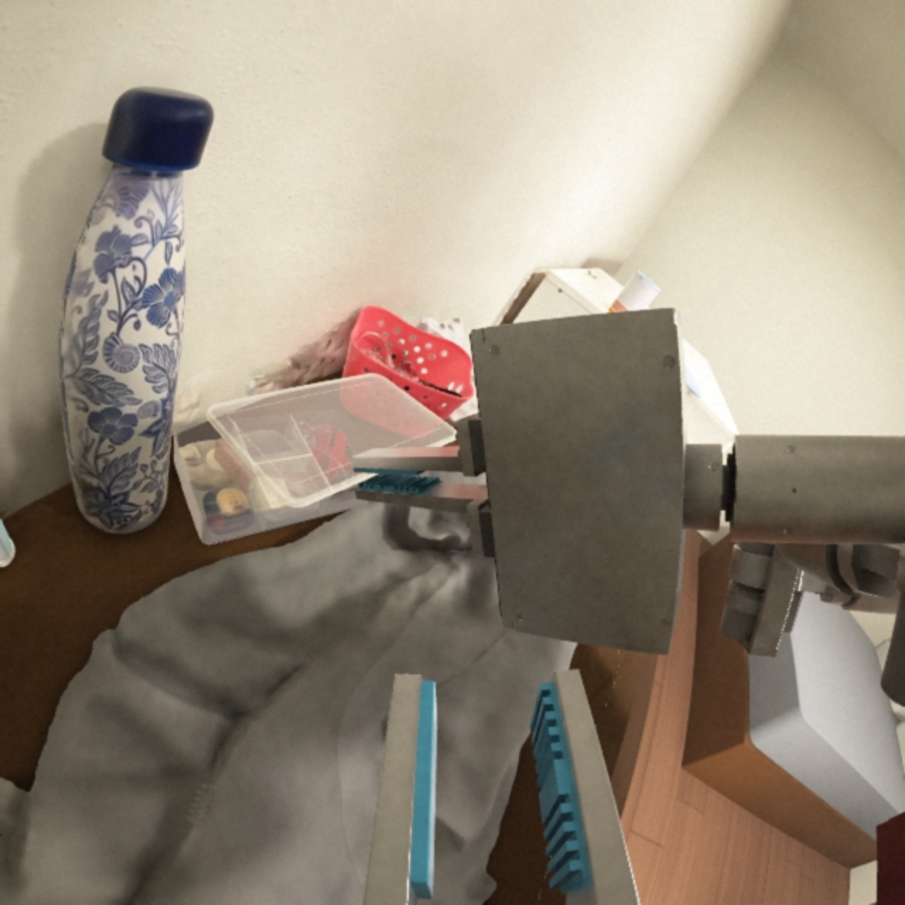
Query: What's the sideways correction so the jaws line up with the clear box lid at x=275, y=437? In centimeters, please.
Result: 11.1 cm to the left, roughly.
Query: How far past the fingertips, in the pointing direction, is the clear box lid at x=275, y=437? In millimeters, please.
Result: 166 mm.
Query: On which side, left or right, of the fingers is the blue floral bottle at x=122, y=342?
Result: Confirmed: left.
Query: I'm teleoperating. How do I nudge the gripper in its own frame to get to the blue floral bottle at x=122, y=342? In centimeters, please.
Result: The gripper should go 15.8 cm to the left, 7.2 cm up and 10.6 cm forward.
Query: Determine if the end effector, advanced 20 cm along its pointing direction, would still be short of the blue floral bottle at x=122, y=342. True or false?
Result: False
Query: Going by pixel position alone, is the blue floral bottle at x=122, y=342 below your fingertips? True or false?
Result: False.
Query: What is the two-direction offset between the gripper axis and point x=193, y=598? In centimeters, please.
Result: In the gripper frame, pointing the fingers straight at point x=193, y=598 calls for a shift of 16.8 cm to the left and 8.6 cm down.
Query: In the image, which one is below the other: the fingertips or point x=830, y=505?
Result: The fingertips appear below point x=830, y=505 in the image.
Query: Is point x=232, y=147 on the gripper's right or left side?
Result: Hmm, left.
